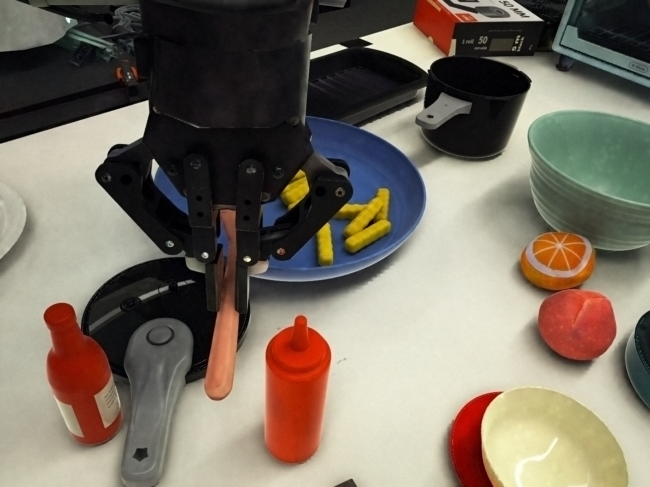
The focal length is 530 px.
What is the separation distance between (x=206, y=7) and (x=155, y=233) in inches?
4.89

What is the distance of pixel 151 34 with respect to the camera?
0.688 ft

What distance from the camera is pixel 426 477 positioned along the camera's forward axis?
12.67 inches

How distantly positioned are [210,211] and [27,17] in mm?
645

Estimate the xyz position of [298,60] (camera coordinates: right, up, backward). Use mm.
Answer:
(-11, 78, -224)

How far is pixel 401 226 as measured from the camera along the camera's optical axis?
48.7 cm

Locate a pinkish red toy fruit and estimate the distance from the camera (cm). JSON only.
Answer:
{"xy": [589, 337], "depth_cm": 37.0}

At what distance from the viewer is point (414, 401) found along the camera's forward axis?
362 mm

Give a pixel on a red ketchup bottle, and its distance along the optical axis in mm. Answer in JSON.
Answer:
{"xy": [286, 421], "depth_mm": 290}

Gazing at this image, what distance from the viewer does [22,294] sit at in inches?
16.02

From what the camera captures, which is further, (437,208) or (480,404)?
(437,208)

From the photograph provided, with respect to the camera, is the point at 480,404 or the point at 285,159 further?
the point at 480,404

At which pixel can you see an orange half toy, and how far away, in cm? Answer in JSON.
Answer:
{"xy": [554, 265], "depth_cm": 43.2}

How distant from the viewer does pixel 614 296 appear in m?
0.457

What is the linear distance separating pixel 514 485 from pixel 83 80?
0.744 meters

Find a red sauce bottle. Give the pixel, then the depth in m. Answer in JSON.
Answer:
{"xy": [79, 353], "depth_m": 0.274}

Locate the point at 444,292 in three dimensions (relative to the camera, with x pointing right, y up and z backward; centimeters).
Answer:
(10.1, -4.2, -44.4)

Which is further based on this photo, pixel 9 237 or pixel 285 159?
pixel 9 237

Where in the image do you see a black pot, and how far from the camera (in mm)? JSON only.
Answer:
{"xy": [488, 101], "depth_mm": 558}

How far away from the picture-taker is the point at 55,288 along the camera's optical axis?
1.360 feet

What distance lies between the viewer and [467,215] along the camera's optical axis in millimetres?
531

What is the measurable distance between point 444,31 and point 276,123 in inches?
28.39
